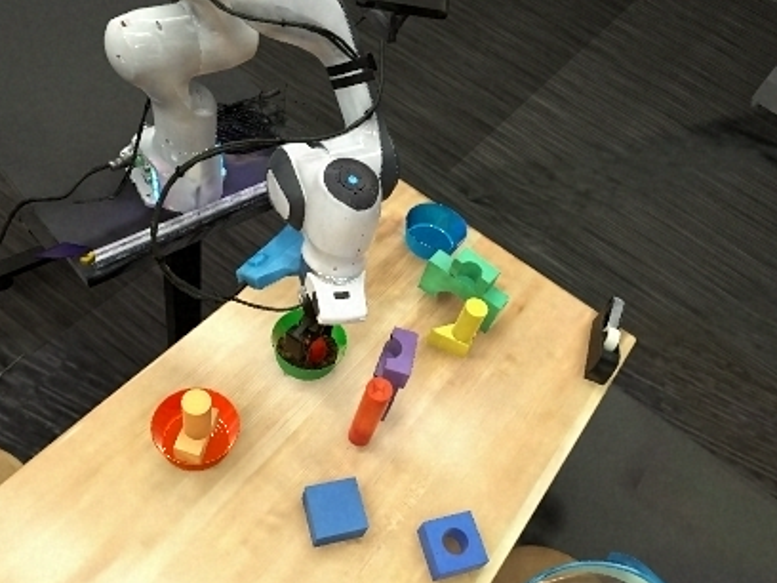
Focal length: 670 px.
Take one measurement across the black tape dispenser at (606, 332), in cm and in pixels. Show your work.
True size ~ 16.8 cm
Edge pixels: (599, 384), (612, 297)
Size in the image = sqrt((612 - 599)**2 + (384 - 297)**2) = 88 px
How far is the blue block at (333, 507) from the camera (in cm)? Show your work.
True size ~ 8.2 cm
Edge pixels: (328, 482), (341, 540)
Size in the image = sqrt((341 - 328)**2 + (540 - 482)**2) = 59 px
Distance = focal length * true size / size in the image = 670 * 8.2 / 59 = 93.1 cm
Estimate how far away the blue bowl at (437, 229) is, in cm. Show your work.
True size ~ 11.7 cm
Edge pixels: (405, 231), (466, 231)
Size in the image = 466 - 405 = 61 px
Distance = focal length * true size / size in the image = 670 * 11.7 / 61 = 128.5 cm
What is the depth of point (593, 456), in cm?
229.2
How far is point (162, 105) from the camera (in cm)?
113.1
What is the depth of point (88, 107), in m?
1.447
